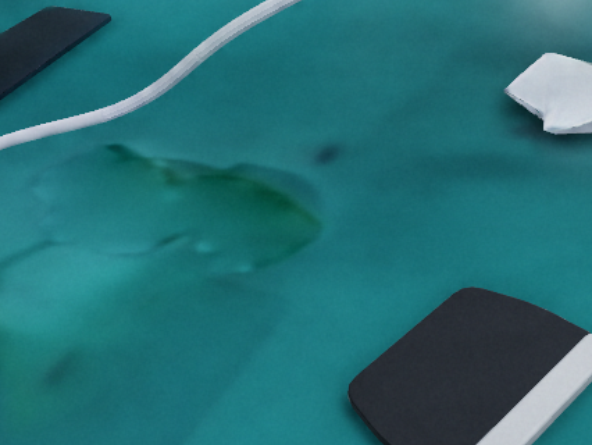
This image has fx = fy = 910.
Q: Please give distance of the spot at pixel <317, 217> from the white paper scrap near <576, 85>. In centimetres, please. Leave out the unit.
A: 9.5
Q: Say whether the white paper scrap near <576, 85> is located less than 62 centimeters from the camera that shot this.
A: yes
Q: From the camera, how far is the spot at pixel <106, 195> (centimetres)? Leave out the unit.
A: 28.7
